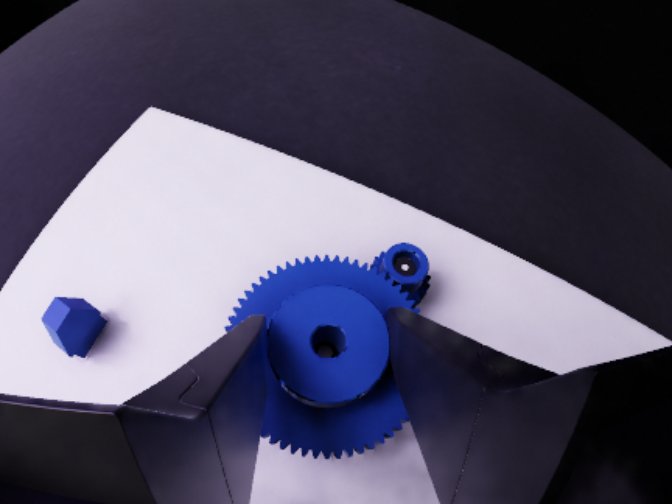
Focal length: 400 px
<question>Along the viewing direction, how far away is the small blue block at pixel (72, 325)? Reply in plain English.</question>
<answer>Maybe 0.113 m.</answer>
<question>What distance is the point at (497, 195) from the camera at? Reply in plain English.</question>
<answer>It's about 0.181 m away.</answer>
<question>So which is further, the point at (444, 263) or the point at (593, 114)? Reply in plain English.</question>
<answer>That's the point at (593, 114).</answer>
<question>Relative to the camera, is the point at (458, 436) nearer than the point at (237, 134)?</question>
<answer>yes</answer>
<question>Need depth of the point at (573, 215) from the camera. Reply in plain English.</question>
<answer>0.180 m, roughly.</answer>
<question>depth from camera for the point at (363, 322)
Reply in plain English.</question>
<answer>Around 0.106 m.</answer>
